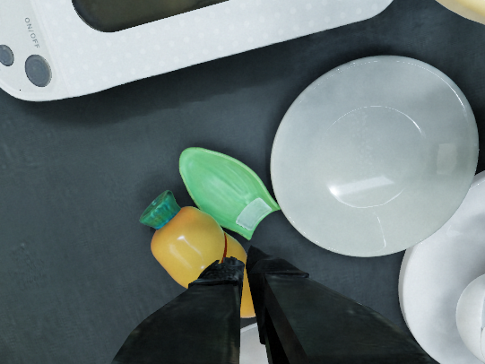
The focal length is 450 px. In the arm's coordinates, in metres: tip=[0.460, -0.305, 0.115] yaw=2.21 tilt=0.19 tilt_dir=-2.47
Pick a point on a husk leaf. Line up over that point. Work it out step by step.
Husk leaf: at (229, 194)
Going straight down, the gripper lands at: (237, 181)
Gap right in the image ≈ -0.004 m
Gap up in the image ≈ -0.007 m
Image right, in the arm's axes = (cos(yaw), sin(yaw)) = (cos(2.21), sin(2.21)) = (-0.597, 0.803)
Image up, in the arm's axes = (-sin(yaw), cos(yaw)) = (-0.803, -0.597)
Move = gap right * image right + gap up * image up = -0.004 * (-0.597, 0.803) + (-0.007) * (-0.803, -0.597) = (0.008, 0.001) m
New position = tip + move = (0.460, -0.305) + (0.008, 0.001) = (0.468, -0.304) m
Distance to move = sqrt(0.008^2 + 0.001^2) = 0.008 m
Lined up already (within 0.02 m)? 0.008 < 0.02, so yes
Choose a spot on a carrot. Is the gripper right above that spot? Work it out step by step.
Carrot: at (191, 240)
Going straight down, the gripper lands at: (237, 181)
Gap right in the image ≈ -0.023 m
Gap up in the image ≈ -0.019 m
Image right, in the arm's axes = (cos(yaw), sin(yaw)) = (cos(2.21), sin(2.21)) = (-0.597, 0.803)
Image up, in the arm's axes = (-sin(yaw), cos(yaw)) = (-0.803, -0.597)
Move = gap right * image right + gap up * image up = -0.023 * (-0.597, 0.803) + (-0.019) * (-0.803, -0.597) = (0.029, -0.007) m
New position = tip + move = (0.460, -0.305) + (0.029, -0.007) = (0.489, -0.312) m
Distance to move = sqrt(0.029^2 + (-0.007)^2) = 0.030 m
Lined up (within 0.02 m)? 0.030 >= 0.02, so no
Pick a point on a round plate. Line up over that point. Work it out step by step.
Round plate: at (379, 117)
Going straight down, the gripper lands at: (237, 181)
Gap right in the image ≈ 0.070 m
Gap up in the image ≈ 0.031 m
Image right, in the arm's axes = (cos(yaw), sin(yaw)) = (cos(2.21), sin(2.21)) = (-0.597, 0.803)
Image up, in the arm's axes = (-sin(yaw), cos(yaw)) = (-0.803, -0.597)
Move = gap right * image right + gap up * image up = 0.070 * (-0.597, 0.803) + 0.031 * (-0.803, -0.597) = (-0.067, 0.038) m
New position = tip + move = (0.460, -0.305) + (-0.067, 0.038) = (0.393, -0.267) m
Distance to move = sqrt((-0.067)^2 + 0.038^2) = 0.077 m
Lined up already (within 0.02 m)? 0.077 >= 0.02, so no
